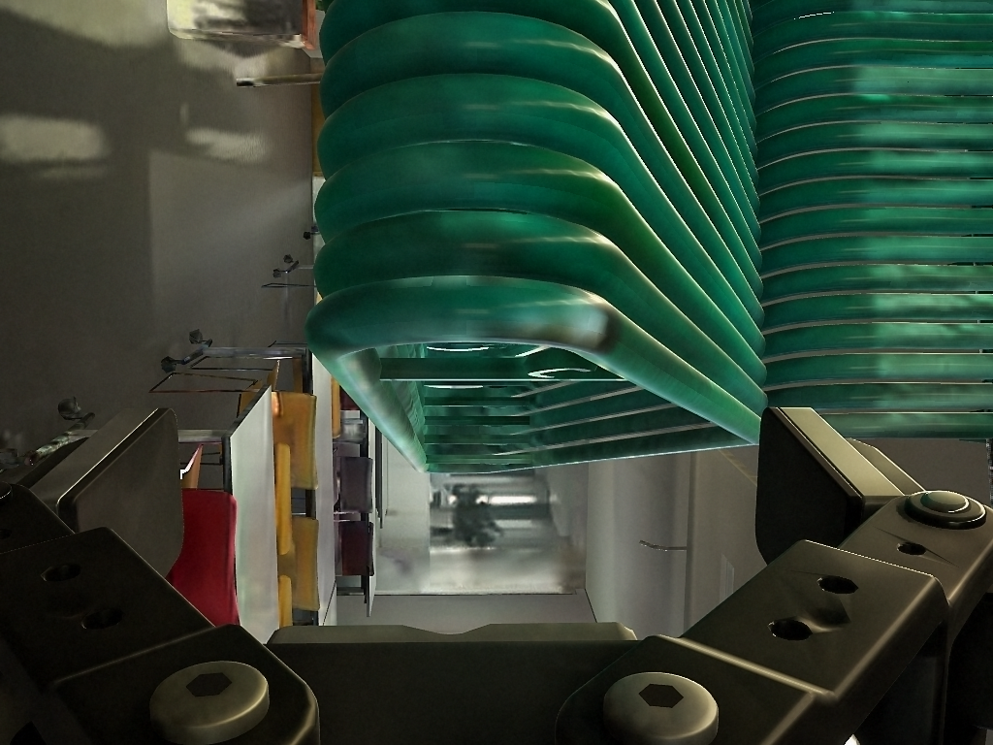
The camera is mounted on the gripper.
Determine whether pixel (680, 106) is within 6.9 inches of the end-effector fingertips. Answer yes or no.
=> Yes.
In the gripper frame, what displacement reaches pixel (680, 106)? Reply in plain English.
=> In the end effector's own frame, reaching pixel (680, 106) takes a move of 1.6 inches to the right, 2.0 inches up and 2.5 inches forward.
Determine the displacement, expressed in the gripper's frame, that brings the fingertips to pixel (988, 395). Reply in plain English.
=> The hand-frame displacement from the fingertips to pixel (988, 395) is 6.1 inches to the right, 1.5 inches down and 6.0 inches forward.
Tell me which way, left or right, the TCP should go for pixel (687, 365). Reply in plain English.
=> In this image, pixel (687, 365) sits on the gripper's right.
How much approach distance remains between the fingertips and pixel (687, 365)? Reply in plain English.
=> The forward offset of pixel (687, 365) from the gripper's fingertips along the gripper's pointing direction is 1.8 inches.
